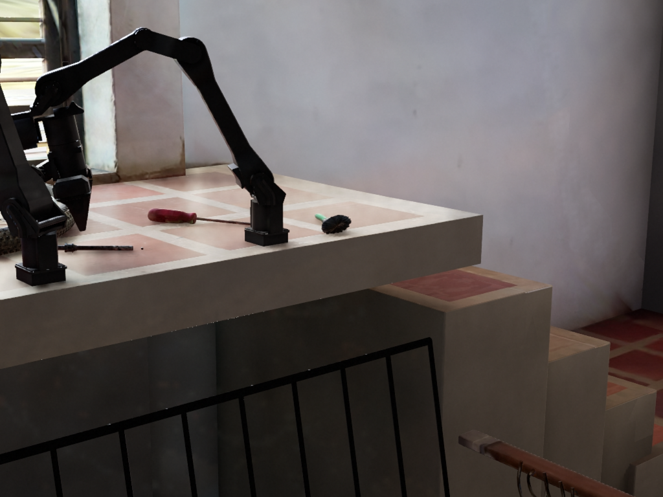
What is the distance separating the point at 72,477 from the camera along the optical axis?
280.7 centimetres

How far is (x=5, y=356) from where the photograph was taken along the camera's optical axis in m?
1.613

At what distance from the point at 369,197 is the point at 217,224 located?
0.465 m

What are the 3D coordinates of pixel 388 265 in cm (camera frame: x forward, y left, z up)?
(211.1, -11.6, -3.4)

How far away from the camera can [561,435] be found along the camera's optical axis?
272.6 cm

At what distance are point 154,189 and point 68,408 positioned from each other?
65.8 cm

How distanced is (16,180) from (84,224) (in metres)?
0.221

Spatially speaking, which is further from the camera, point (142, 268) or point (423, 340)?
point (423, 340)

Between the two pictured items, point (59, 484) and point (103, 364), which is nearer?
point (59, 484)

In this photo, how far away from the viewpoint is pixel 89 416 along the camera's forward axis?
2.807 m

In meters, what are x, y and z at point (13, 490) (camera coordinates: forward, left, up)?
(2.699, 0.830, -0.631)

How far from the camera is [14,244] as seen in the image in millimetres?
1873

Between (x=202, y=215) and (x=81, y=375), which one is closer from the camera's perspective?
(x=202, y=215)

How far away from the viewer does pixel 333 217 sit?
2.066 metres

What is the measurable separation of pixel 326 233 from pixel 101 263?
1.534ft

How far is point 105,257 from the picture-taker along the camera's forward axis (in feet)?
6.116

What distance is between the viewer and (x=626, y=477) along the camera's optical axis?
9.893 ft
